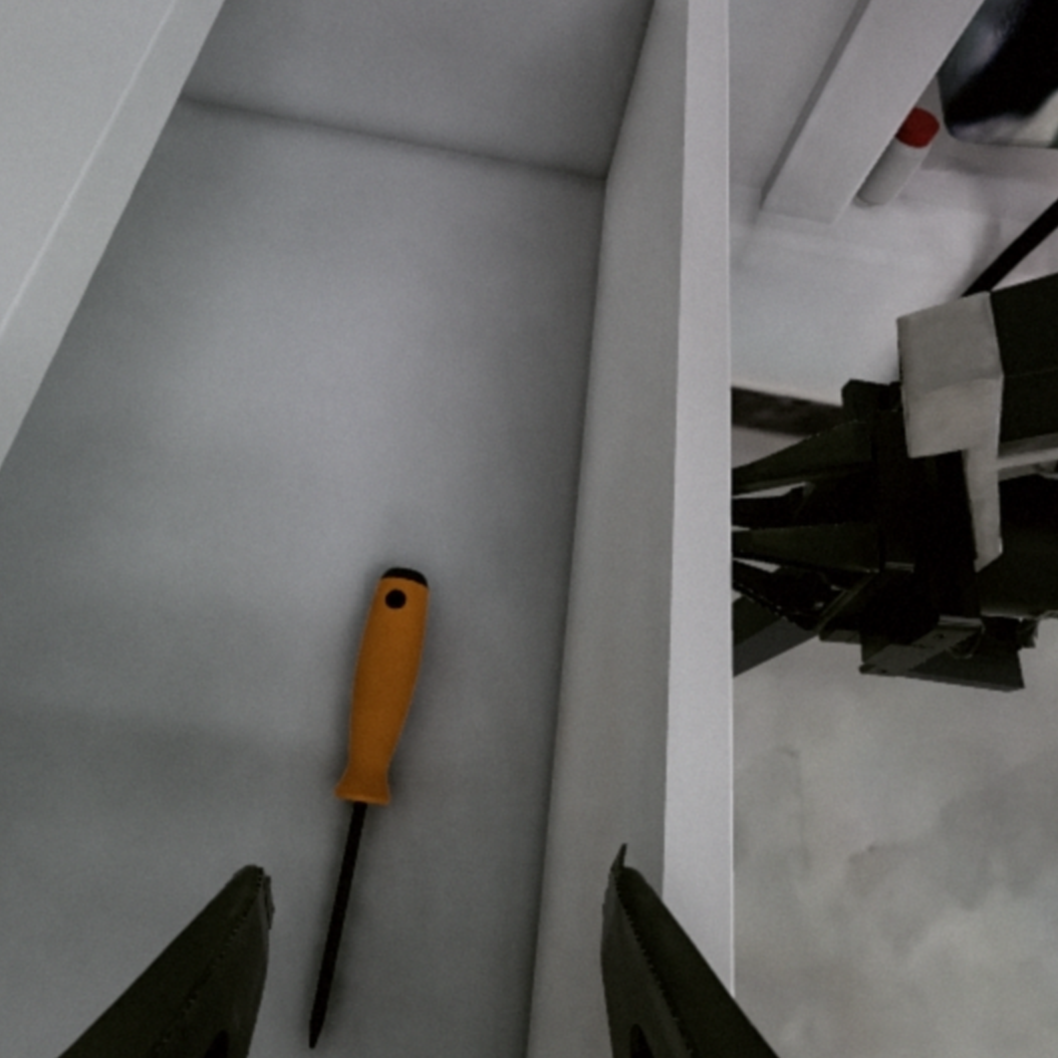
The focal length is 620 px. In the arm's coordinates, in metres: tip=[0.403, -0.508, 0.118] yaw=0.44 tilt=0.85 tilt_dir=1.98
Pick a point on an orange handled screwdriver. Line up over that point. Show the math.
Orange handled screwdriver: pixel (372, 745)
Spot straight below the gripper: (435, 851)
Gap right in the image ≈ -0.027 m
Gap up in the image ≈ 0.038 m
Image right, in the arm's axes = (cos(yaw), sin(yaw)) = (cos(0.44), sin(0.44)) = (0.905, 0.426)
Image up, in the arm's axes = (-sin(yaw), cos(yaw)) = (-0.426, 0.905)
Move = gap right × image right + gap up × image up = -0.027 × (0.905, 0.426) + 0.038 × (-0.426, 0.905) = (-0.041, 0.023) m
Goal = tip + move = (0.403, -0.508) + (-0.041, 0.023) = (0.362, -0.485) m
Distance to move = √((-0.041)² + 0.023²) = 0.047 m
Lined up to begin with (within 0.02 m)? 0.047 ≥ 0.02, so no
